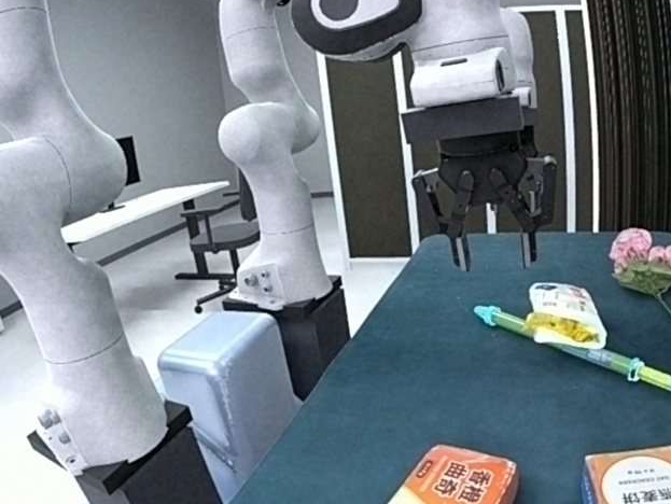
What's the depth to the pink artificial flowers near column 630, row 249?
78.9 centimeters
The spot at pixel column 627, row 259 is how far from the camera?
77.9 centimeters
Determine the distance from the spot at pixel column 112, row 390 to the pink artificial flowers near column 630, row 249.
90.5 centimeters
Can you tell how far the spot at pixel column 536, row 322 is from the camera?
57.7 centimeters
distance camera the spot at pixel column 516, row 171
39.0 centimeters
